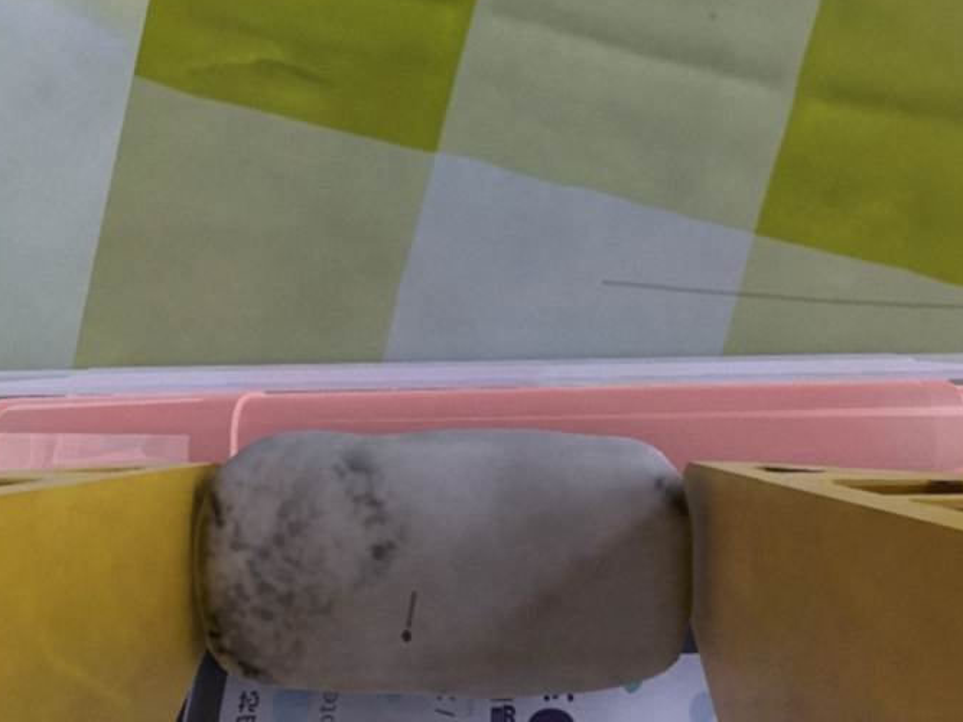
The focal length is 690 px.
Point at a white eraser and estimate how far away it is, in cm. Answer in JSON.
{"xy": [465, 563], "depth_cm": 6.5}
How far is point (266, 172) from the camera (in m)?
0.114
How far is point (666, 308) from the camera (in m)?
0.115
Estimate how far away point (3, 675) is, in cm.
4.4
